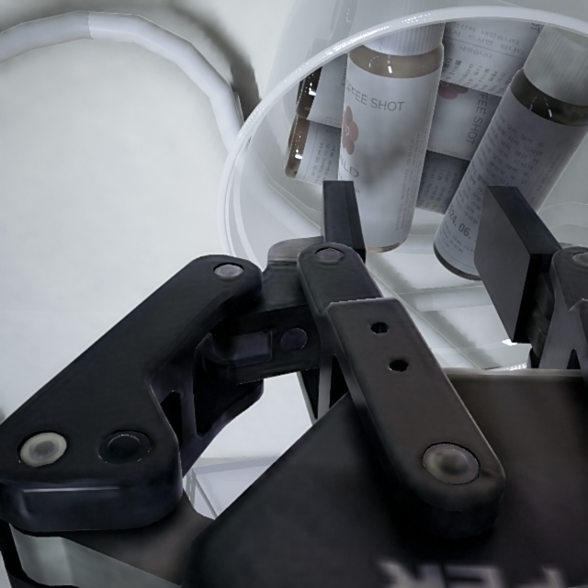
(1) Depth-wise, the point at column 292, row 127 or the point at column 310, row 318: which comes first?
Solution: point at column 310, row 318
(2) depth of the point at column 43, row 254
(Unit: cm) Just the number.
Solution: 28.7
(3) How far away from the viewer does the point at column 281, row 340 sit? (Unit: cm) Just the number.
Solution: 12.6
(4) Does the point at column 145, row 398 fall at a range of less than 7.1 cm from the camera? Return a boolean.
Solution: False
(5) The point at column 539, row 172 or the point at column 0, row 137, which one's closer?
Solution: point at column 539, row 172
